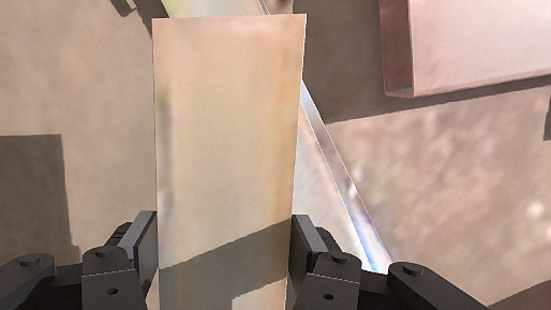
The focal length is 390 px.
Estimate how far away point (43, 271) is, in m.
0.101
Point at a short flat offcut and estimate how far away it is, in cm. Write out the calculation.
Position in the image: (211, 271)
Opposite edges: (155, 168), (295, 165)
Apparent size = √((295 - 155)² + (168 - 165)²) = 140 px
Physical size ≈ 5.1 cm
Depth = focal length × physical size / apparent size = 390 × 5.1 / 140 = 14.2 cm
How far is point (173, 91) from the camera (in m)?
0.135
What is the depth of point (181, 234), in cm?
15.0
